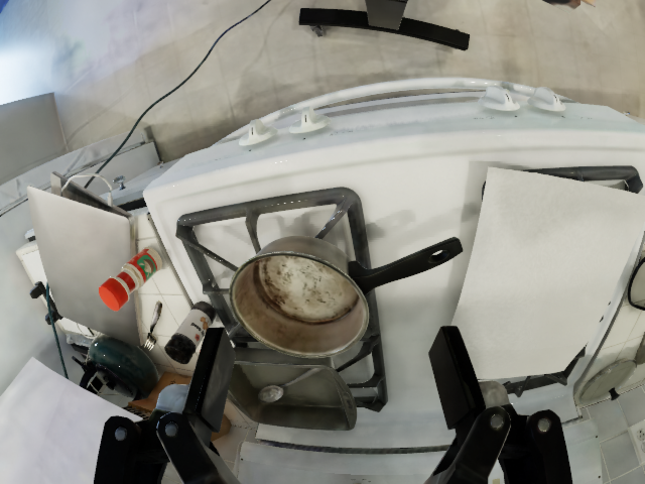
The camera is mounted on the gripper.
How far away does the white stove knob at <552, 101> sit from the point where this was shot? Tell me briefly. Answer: The white stove knob at <552, 101> sits about 26.3 cm away.
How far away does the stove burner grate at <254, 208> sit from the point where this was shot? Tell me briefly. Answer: The stove burner grate at <254, 208> sits about 34.9 cm away.
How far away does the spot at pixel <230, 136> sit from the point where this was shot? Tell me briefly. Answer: The spot at pixel <230, 136> sits about 47.2 cm away.
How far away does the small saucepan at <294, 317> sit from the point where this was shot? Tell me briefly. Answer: The small saucepan at <294, 317> sits about 40.2 cm away.
